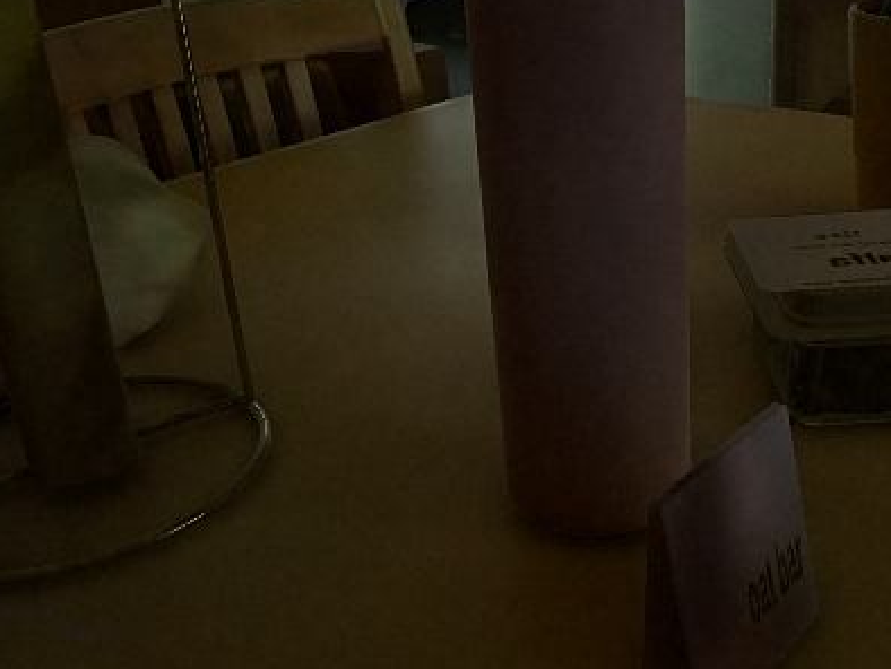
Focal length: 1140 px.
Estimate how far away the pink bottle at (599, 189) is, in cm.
37.8
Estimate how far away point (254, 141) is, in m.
1.024
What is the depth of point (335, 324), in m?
0.601
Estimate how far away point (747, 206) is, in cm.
73.8
